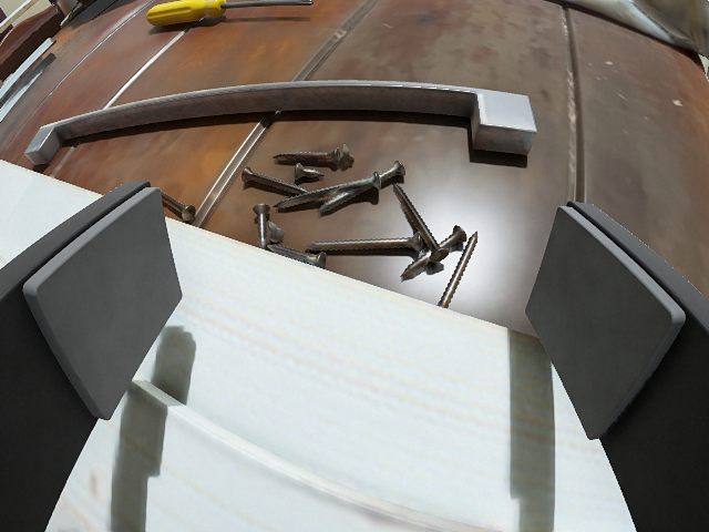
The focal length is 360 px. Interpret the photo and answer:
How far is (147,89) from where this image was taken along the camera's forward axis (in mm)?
172

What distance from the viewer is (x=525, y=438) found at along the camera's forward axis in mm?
70

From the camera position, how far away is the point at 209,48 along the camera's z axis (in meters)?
0.18

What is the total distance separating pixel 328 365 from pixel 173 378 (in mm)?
43

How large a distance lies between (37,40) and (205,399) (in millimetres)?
1103

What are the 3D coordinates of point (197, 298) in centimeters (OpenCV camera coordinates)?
(-4.4, 0.9, 9.3)

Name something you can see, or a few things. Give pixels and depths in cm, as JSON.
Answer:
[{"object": "silver bar handle", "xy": [494, 120], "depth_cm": 11.3}]

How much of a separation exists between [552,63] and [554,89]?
26 millimetres

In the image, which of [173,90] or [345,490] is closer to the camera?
[345,490]

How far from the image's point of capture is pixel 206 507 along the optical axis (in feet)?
0.19

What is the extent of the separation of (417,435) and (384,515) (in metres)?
0.02

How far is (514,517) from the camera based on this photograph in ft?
0.20

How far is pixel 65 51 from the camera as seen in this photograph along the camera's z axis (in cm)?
25.7

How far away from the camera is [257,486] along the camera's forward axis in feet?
0.20

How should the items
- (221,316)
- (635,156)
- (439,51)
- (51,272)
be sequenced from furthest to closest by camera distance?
(439,51) > (635,156) > (221,316) > (51,272)

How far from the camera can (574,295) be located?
5.6 cm

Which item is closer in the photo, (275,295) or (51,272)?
(51,272)

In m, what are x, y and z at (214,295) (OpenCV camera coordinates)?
(-0.039, 0.008, 0.092)
